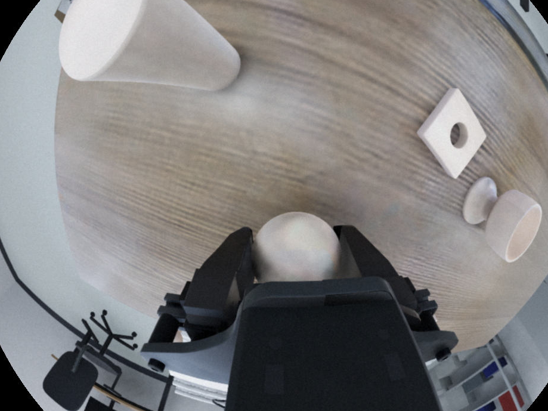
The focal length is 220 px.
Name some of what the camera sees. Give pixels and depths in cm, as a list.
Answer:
- wooden square block (436, 137): 10.1 cm
- wooden egg cup (502, 234): 8.3 cm
- tall wooden cylinder (105, 40): 2.5 cm

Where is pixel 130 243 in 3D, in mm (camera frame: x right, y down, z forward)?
(-126, 33, 162)

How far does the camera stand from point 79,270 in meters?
0.19

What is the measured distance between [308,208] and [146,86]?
13.1cm

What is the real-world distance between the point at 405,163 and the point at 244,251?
0.11m

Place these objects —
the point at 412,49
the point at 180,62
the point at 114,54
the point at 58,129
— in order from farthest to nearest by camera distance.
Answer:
1. the point at 58,129
2. the point at 412,49
3. the point at 180,62
4. the point at 114,54

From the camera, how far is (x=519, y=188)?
0.375 ft

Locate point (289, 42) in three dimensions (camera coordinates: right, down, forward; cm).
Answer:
(0.7, -8.8, 9.5)

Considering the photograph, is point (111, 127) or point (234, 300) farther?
point (111, 127)

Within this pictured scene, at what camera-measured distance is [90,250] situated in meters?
0.17

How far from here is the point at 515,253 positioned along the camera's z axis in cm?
8.5

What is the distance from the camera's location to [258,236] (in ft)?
0.30

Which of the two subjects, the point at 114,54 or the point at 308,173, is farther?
the point at 308,173

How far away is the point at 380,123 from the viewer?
111 millimetres

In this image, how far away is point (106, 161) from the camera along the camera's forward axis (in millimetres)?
131

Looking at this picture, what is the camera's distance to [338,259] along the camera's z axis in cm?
8.5

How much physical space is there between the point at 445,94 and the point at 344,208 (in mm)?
103

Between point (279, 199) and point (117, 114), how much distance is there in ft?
0.42
